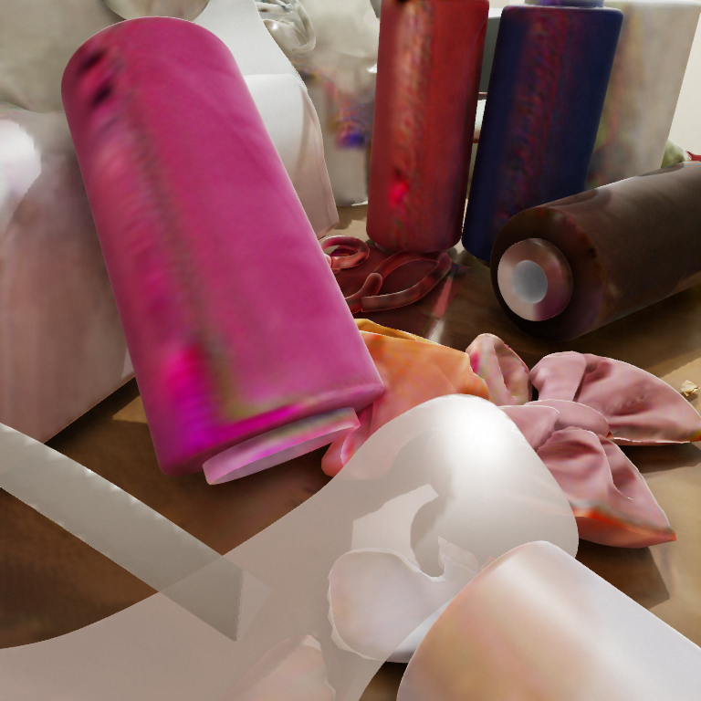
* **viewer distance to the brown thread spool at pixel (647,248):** 8 inches
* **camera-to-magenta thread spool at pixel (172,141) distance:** 5 inches
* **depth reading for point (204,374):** 4 inches
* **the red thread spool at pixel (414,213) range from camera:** 10 inches
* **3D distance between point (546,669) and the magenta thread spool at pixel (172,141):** 5 inches
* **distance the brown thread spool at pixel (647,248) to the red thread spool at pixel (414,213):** 4 inches
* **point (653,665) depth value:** 3 inches
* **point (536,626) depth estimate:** 3 inches
